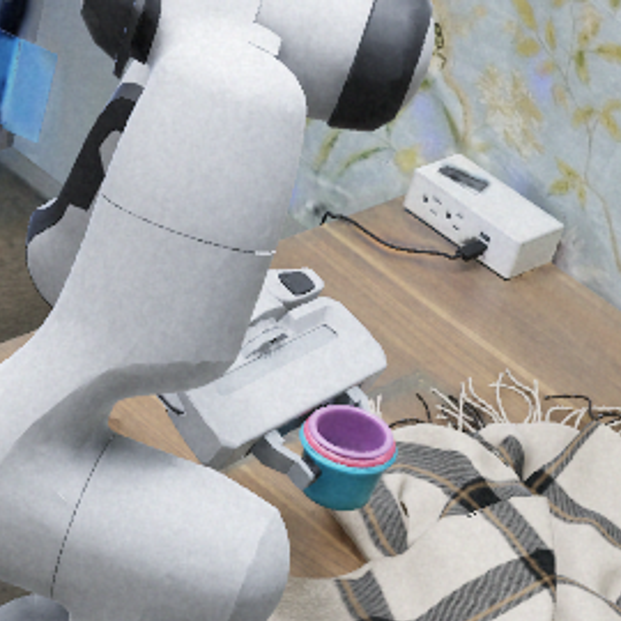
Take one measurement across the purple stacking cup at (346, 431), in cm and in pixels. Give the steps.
True span ≈ 6.5 cm
Endpoints: (308, 419), (390, 446)
Span in the image = √((390 - 308)² + (446 - 419)²) = 86 px
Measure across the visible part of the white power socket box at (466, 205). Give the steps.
True span ≈ 15.4 cm
Endpoints: (416, 170), (547, 262)
Span in the image = √((547 - 416)² + (262 - 170)²) = 160 px
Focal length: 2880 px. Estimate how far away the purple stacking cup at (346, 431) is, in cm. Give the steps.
Depth = focal length · true span / span in the image = 2880 · 6.5 / 86 = 217.7 cm
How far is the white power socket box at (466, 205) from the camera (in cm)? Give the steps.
Depth = focal length · true span / span in the image = 2880 · 15.4 / 160 = 277.2 cm
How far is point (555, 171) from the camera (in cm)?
276.0
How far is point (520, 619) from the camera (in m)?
2.276
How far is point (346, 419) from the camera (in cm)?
218.5
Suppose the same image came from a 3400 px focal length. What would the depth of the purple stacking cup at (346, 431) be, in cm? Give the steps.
Depth = focal length · true span / span in the image = 3400 · 6.5 / 86 = 257.0 cm
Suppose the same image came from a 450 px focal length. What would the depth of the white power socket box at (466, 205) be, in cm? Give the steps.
Depth = focal length · true span / span in the image = 450 · 15.4 / 160 = 43.3 cm
